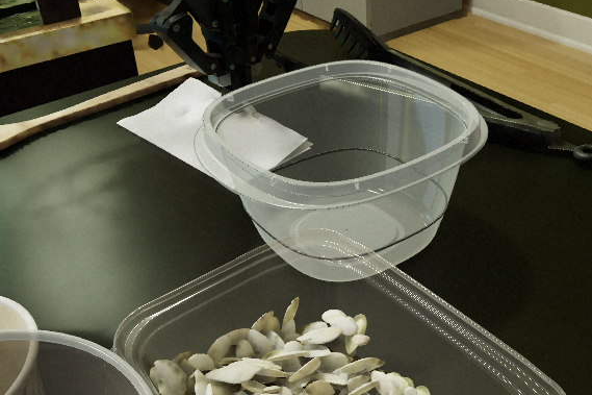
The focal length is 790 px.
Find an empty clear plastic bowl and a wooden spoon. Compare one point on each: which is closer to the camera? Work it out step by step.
Empty clear plastic bowl: pixel (311, 141), depth ≈ 56.7 cm
Wooden spoon: pixel (146, 85), depth ≈ 73.7 cm
Comparison: 56.7 < 73.7
Closer: empty clear plastic bowl
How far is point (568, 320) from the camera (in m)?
0.45
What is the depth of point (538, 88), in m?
2.42
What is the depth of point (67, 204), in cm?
58.7
